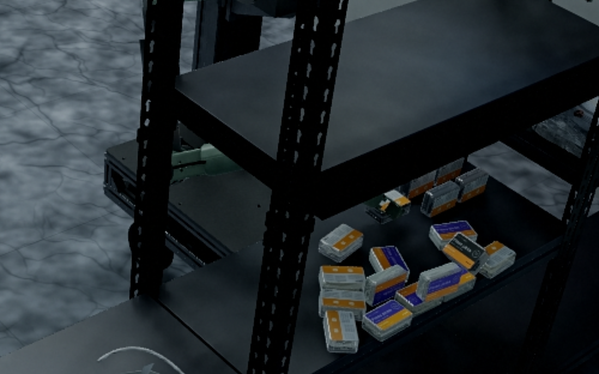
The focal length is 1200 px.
| camera-to-clear floss pick box seen at 381,285 distance | 2.31 meters |
| less depth (the surface at 219,299 vs the surface at 189,240) | the surface at 219,299 |
| the surface at 230,110 z-depth | 1.98 meters |
| farther item, the surface at 448,6 vs the surface at 308,230 | the surface at 448,6 |
| viewer distance to the surface at 22,77 | 3.98 meters |
| true distance the clear floss pick box seen at 381,285 to the surface at 189,240 | 0.75 meters |
